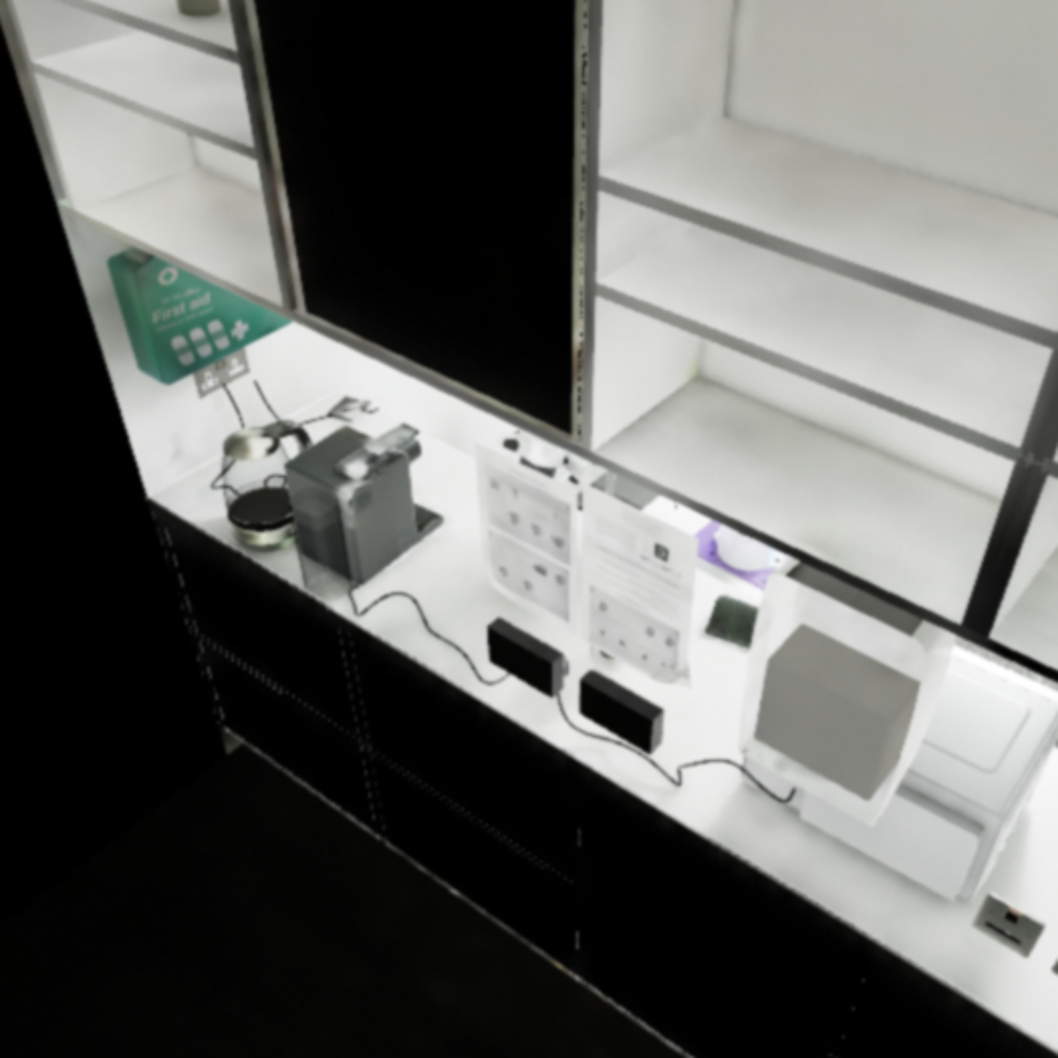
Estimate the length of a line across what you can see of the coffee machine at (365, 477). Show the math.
Real size ≈ 29.2 cm
Endpoints: (332, 431), (414, 545)
Size in the image = √((414 - 332)² + (545 - 431)²) = 140 px
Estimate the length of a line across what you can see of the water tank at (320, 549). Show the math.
Real size ≈ 24.0 cm
Endpoints: (310, 487), (329, 602)
Size in the image = √((329 - 310)² + (602 - 487)²) = 117 px
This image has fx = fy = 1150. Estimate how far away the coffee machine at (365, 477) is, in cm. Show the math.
Distance from the camera = focal length × real size / size in the image = 1150 × 29.2 / 140 = 239.9 cm
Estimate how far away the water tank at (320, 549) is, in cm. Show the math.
Distance from the camera = focal length × real size / size in the image = 1150 × 24.0 / 117 = 235.9 cm
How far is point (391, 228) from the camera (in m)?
1.622
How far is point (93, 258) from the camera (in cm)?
222.2
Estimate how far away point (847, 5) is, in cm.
133.0
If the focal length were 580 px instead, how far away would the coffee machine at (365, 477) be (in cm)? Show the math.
Distance from the camera = focal length × real size / size in the image = 580 × 29.2 / 140 = 121.0 cm
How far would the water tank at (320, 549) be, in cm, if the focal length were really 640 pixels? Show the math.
Distance from the camera = focal length × real size / size in the image = 640 × 24.0 / 117 = 131.3 cm
